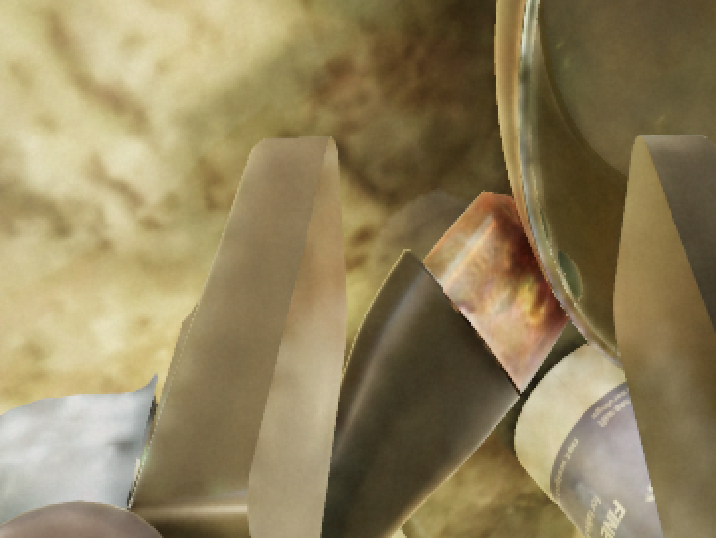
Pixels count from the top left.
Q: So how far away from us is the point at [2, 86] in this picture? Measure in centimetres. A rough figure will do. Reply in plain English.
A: Approximately 14 cm.
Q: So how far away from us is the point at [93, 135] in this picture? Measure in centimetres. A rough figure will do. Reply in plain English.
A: Approximately 15 cm.
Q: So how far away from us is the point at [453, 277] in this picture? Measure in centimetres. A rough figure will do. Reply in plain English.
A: Approximately 15 cm.
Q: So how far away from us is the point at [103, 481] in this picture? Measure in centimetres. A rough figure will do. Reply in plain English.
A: Approximately 5 cm.
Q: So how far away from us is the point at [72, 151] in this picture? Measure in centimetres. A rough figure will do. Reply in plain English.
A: Approximately 15 cm.
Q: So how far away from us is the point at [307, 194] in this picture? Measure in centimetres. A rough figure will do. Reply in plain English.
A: Approximately 7 cm.
